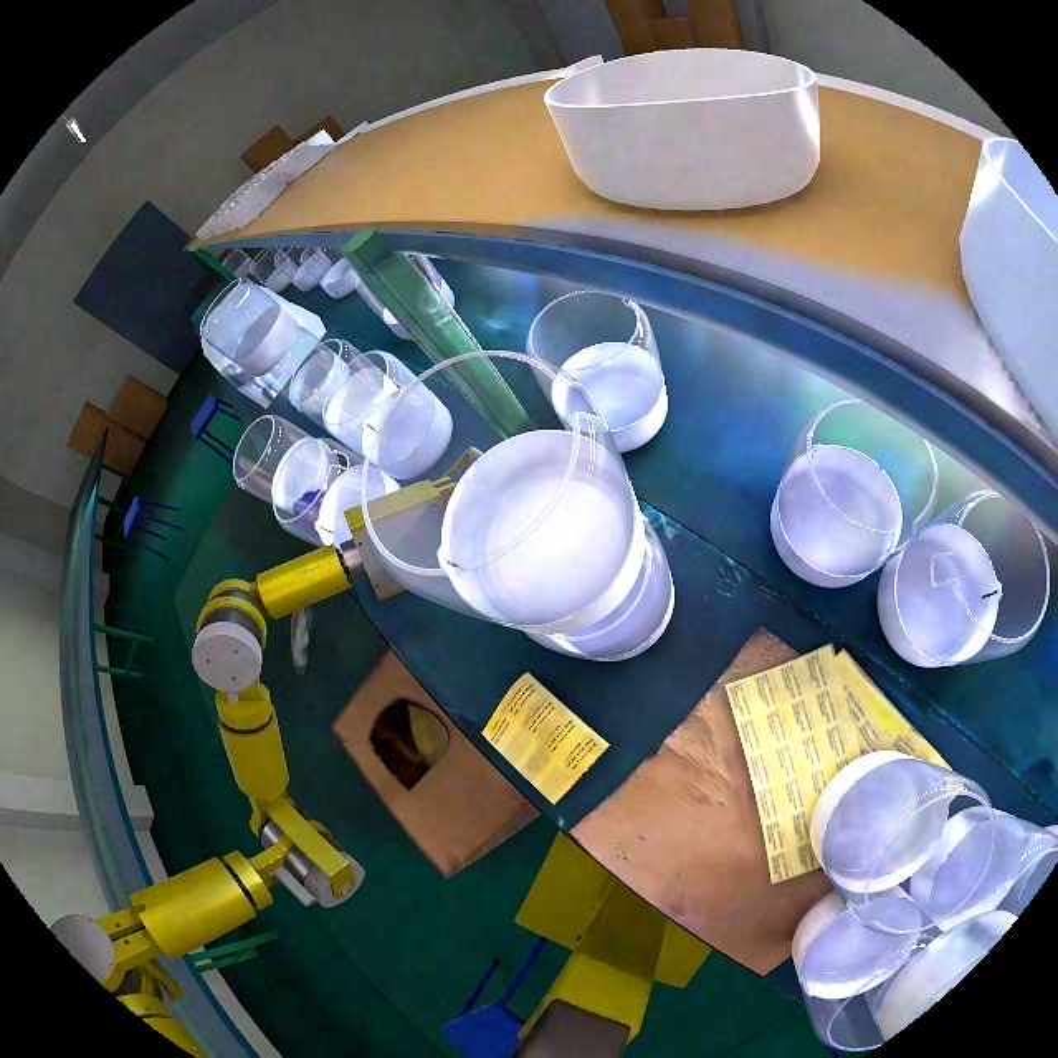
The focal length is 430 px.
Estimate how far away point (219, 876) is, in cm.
25.9
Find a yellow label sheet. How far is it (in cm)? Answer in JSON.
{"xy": [786, 710], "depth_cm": 43.5}
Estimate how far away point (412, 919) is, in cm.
114.9
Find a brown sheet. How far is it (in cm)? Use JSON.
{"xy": [703, 870], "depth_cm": 40.4}
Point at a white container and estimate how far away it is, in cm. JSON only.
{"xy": [627, 154], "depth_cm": 15.1}
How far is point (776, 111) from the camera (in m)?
0.104
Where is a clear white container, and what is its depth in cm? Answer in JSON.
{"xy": [526, 549], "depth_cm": 21.1}
